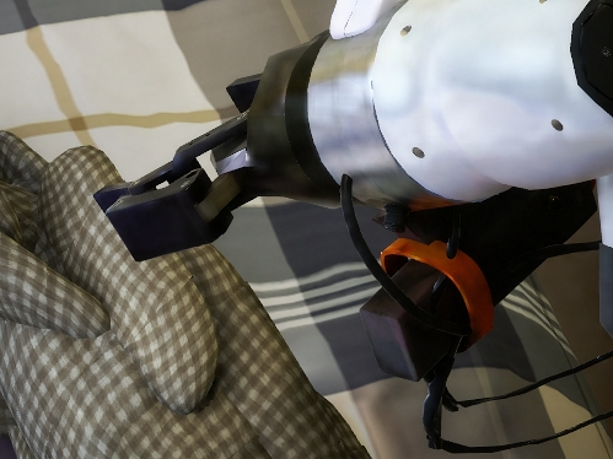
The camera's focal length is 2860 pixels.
Please report the distance between the lens and point column 450, row 114. No need to be exact. In this image, the depth of point column 450, row 114 is roughly 1.1 meters.
how much behind point column 226, row 125 is point column 555, row 350
No need to be exact. The difference in camera distance, point column 555, row 350 minus point column 226, row 125, is 0.4 meters.
What's the spatial distance between point column 436, row 397 and point column 555, row 350? No need to be exact. Point column 436, row 397 and point column 555, row 350 sit about 0.4 meters from each other.
Give the depth of point column 565, row 9 relative to the camera. No need to be exact. Measured from the camera, point column 565, row 9 is 1.1 meters away.
I'm trying to figure out if point column 533, row 354 or point column 493, row 147 is closer to the camera. Which? Between point column 533, row 354 and point column 493, row 147, the one closer to the camera is point column 493, row 147.
